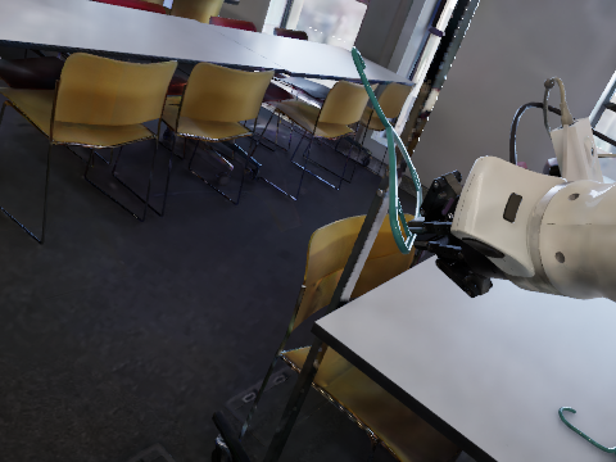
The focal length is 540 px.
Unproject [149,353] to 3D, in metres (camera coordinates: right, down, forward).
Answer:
(-0.524, 0.407, 1.826)

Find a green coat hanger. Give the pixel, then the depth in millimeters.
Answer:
(403,247), 512 millimeters

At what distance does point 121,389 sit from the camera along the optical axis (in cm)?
166.3

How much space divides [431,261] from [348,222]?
0.24 m

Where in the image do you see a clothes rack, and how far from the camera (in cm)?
(413, 130), 90.9 cm

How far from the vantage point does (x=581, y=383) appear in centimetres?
109.6

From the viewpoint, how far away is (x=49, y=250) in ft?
6.99

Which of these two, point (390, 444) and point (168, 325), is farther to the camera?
point (168, 325)

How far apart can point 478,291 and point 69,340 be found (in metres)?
1.58

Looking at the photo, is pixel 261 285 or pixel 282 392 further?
pixel 261 285

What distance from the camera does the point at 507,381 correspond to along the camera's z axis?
1.01m

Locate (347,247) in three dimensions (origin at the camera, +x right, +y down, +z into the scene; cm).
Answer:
(10.8, 4.4, 146.4)

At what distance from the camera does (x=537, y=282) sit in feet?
1.28

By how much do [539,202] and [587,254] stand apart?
60 millimetres

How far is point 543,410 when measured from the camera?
3.191 ft

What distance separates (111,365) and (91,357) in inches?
2.56

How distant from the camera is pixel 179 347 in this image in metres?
1.89

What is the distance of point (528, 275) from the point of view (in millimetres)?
385

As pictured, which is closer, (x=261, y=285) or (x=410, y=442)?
(x=410, y=442)
